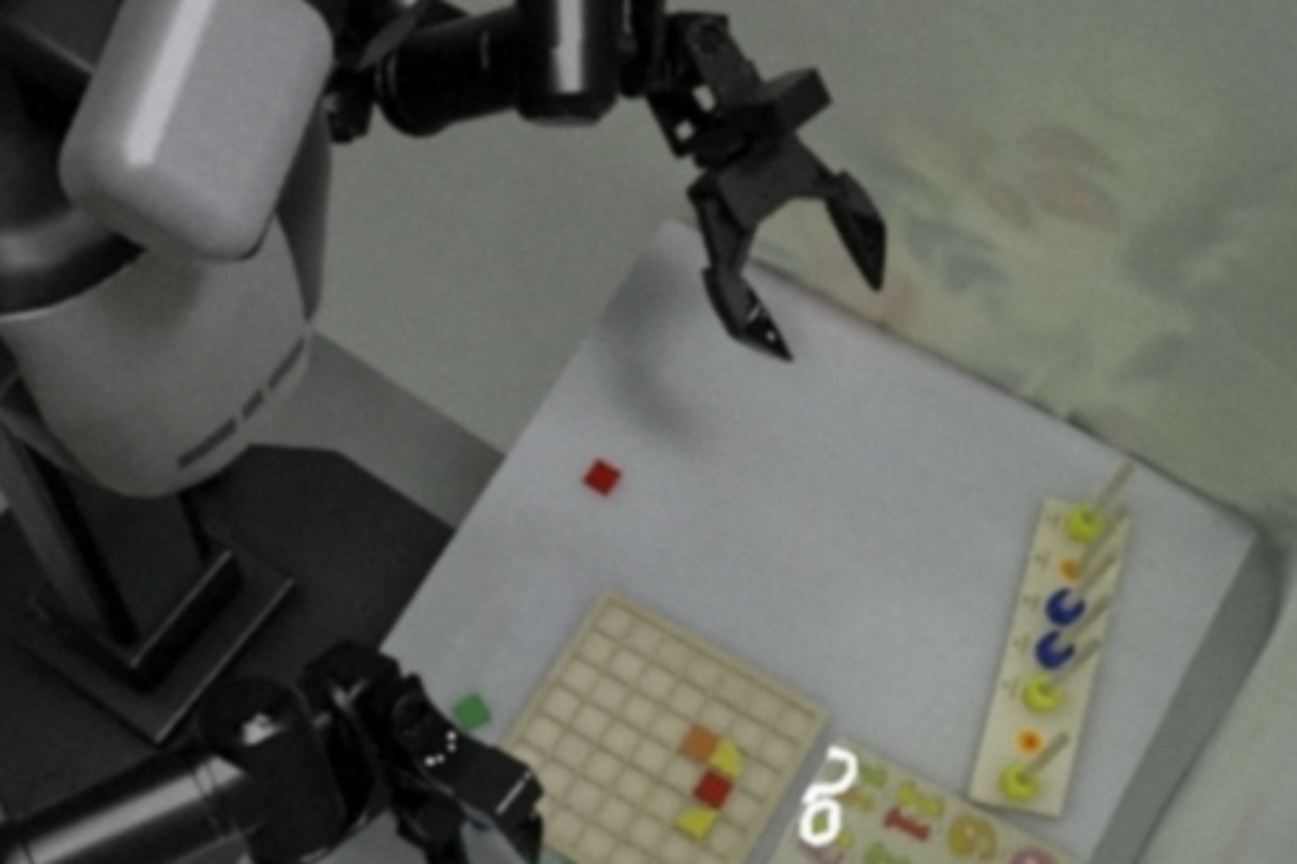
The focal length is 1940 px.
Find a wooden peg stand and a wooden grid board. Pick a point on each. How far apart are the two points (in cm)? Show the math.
Wooden peg stand: at (1017, 727), depth ≈ 165.3 cm
Wooden grid board: at (580, 755), depth ≈ 165.3 cm
Gap in the image plane ≈ 37.2 cm
Depth gap = 165.3 − 165.3 = 0.0 cm
Distance = √(gap in the image plane² + depth gap²) = √(37.2² + 0.0²) = 37.2 cm
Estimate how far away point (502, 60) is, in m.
1.420
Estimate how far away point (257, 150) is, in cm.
104.8
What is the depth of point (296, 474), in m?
2.264
